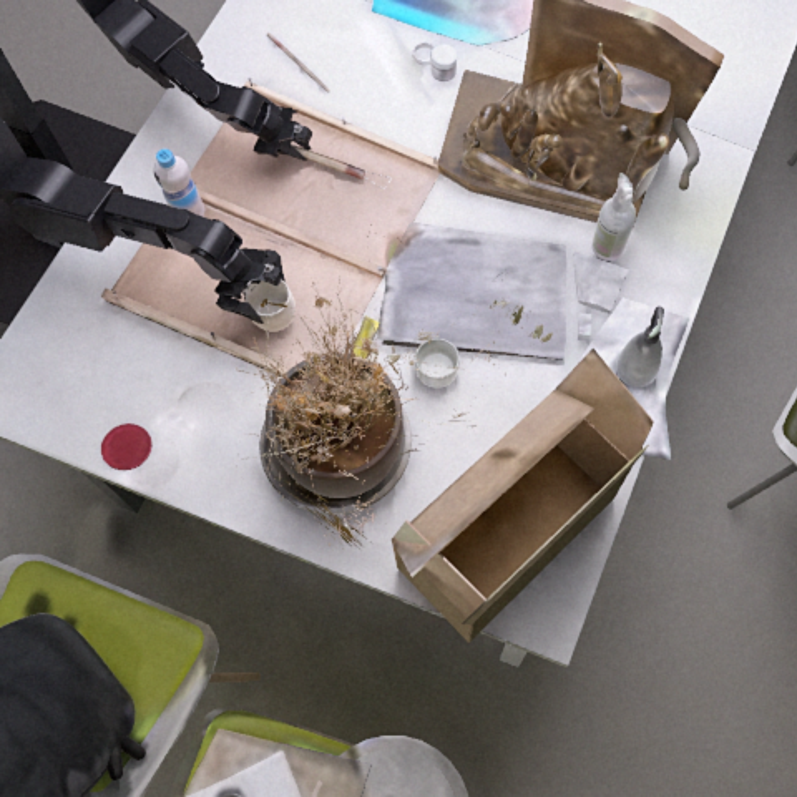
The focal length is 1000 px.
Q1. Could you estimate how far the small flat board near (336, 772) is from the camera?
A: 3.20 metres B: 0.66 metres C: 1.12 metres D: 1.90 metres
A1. D

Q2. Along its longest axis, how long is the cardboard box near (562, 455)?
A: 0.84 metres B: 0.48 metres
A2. B

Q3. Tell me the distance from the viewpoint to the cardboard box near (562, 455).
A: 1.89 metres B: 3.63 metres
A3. A

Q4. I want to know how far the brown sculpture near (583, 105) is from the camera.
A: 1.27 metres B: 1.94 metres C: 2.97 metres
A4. B

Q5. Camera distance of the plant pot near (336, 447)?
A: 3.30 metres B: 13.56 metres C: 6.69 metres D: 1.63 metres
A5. D

